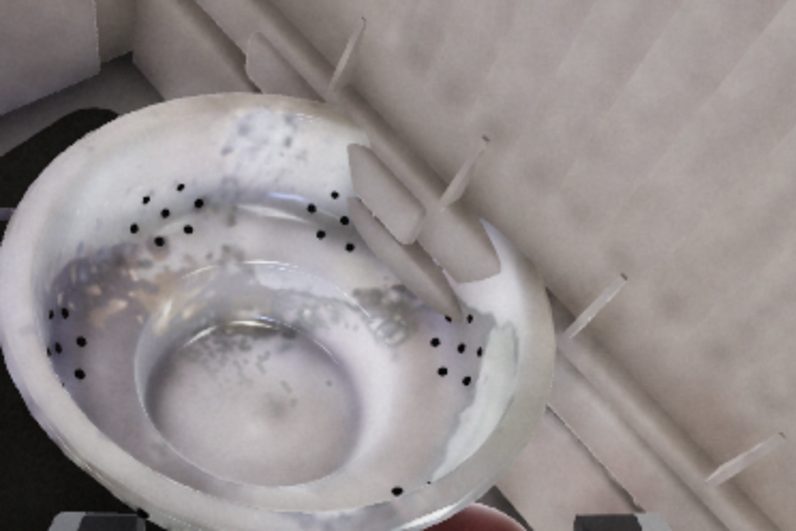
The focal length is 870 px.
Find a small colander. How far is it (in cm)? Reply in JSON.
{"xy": [257, 292], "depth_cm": 20.4}
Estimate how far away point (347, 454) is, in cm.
19.2
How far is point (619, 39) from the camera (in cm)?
13.4
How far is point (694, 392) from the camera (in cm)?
15.7
